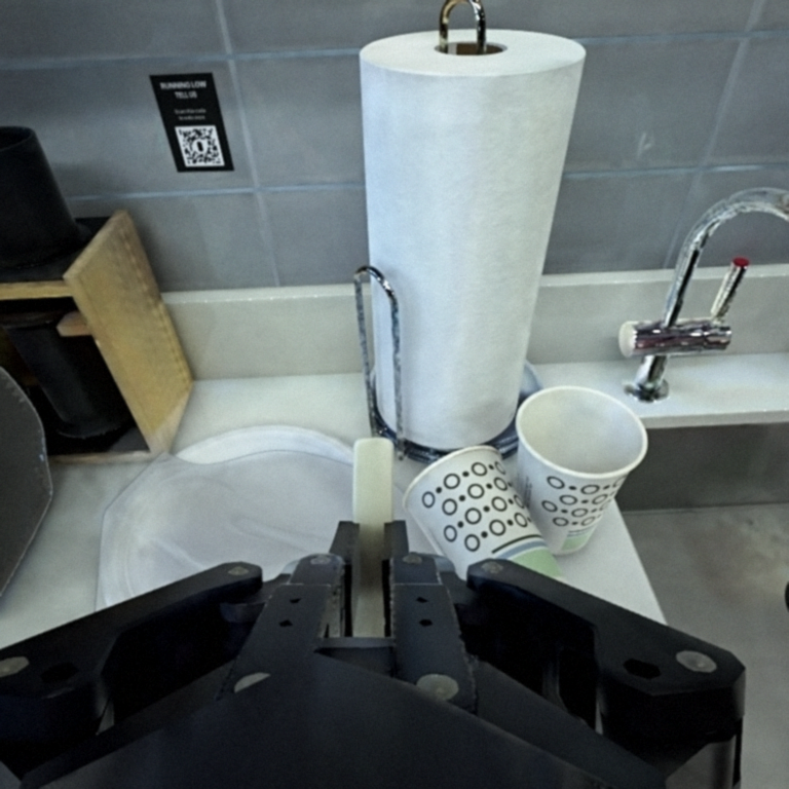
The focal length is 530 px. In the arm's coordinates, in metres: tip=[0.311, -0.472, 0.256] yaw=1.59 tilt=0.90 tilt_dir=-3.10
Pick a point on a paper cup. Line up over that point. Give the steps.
Paper cup: at (560, 441)
Where the gripper would land: (394, 749)
Offset right in the picture ≈ 0.139 m
Offset up in the picture ≈ 0.200 m
Picture right, in the arm's axes = (cos(yaw), sin(yaw)) = (cos(1.59), sin(1.59)) = (-0.019, 1.000)
Picture up, in the arm's axes = (-sin(yaw), cos(yaw)) = (-1.000, -0.019)
Move = offset right × picture right + offset up × picture up = 0.139 × (-0.019, 1.000) + 0.200 × (-1.000, -0.019) = (-0.203, 0.135) m
Target = tip + move = (0.311, -0.472) + (-0.203, 0.135) = (0.108, -0.337) m
Distance to move = √((-0.203)² + 0.135²) = 0.244 m
Lined up to begin with (within 0.02 m)? 0.244 ≥ 0.02, so no
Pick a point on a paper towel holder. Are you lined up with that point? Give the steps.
Paper towel holder: at (384, 430)
Where the gripper would land: (394, 749)
Offset right in the picture ≈ -0.008 m
Offset up in the picture ≈ 0.250 m
Picture right, in the arm's axes = (cos(yaw), sin(yaw)) = (cos(1.59), sin(1.59)) = (-0.019, 1.000)
Picture up, in the arm's axes = (-sin(yaw), cos(yaw)) = (-1.000, -0.019)
Move = offset right × picture right + offset up × picture up = -0.008 × (-0.019, 1.000) + 0.250 × (-1.000, -0.019) = (-0.250, -0.013) m
Target = tip + move = (0.311, -0.472) + (-0.250, -0.013) = (0.061, -0.485) m
Distance to move = √((-0.250)² + (-0.013)²) = 0.250 m
Lined up (within 0.02 m)? 0.250 ≥ 0.02, so no
